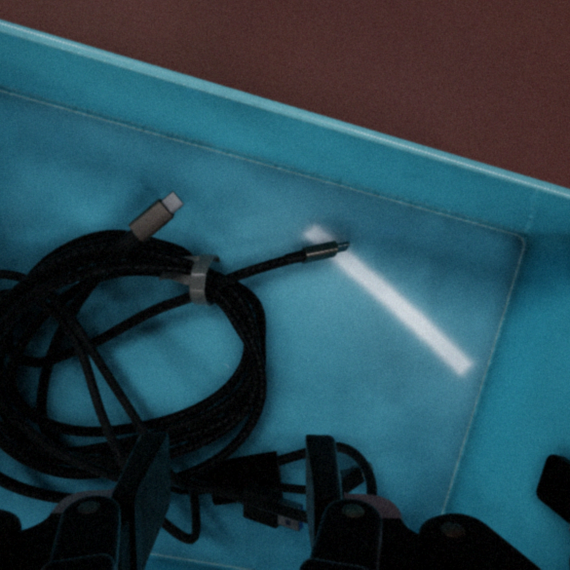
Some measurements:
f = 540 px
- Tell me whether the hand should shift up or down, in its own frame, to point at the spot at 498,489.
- It's down.
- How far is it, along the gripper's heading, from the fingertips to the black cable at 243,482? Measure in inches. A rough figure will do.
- The black cable at 243,482: 5 in.
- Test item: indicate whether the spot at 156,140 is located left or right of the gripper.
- Easy: left.
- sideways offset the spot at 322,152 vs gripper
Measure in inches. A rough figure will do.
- For the spot at 322,152: 1 in right.
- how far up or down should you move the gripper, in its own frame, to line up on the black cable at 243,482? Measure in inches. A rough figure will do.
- Move the gripper 3 in down.
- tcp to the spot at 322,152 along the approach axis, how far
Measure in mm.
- Close to 76 mm.
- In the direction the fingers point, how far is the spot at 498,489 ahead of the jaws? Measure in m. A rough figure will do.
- Around 0.12 m to go.
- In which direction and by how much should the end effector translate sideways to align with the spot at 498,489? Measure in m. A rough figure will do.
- About 0.12 m right.
